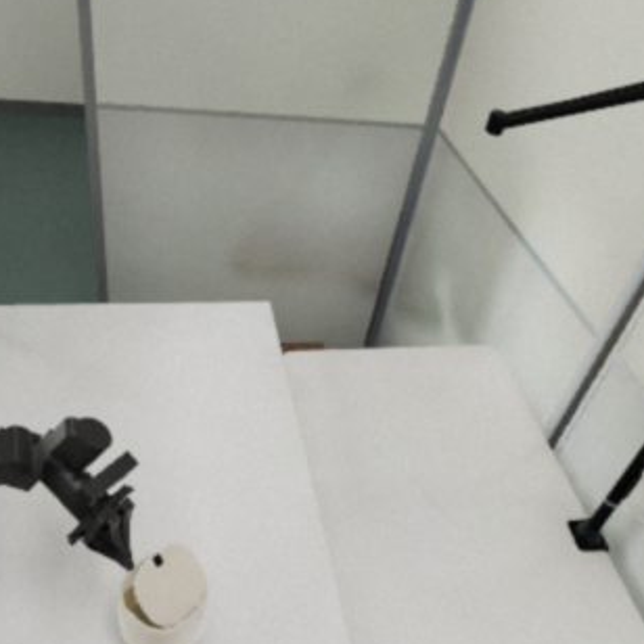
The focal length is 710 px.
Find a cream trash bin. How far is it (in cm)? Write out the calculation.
Pixel: (162, 590)
Endpoints: (123, 633), (205, 579)
Size in the image = sqrt((205 - 123)**2 + (633 - 579)**2) = 98 px
Actual size ~ 16.2 cm
Distance = focal length * actual size / size in the image = 710 * 16.2 / 98 = 117.4 cm
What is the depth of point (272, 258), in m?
2.425
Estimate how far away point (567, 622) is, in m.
1.383
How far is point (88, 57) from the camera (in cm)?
185.7
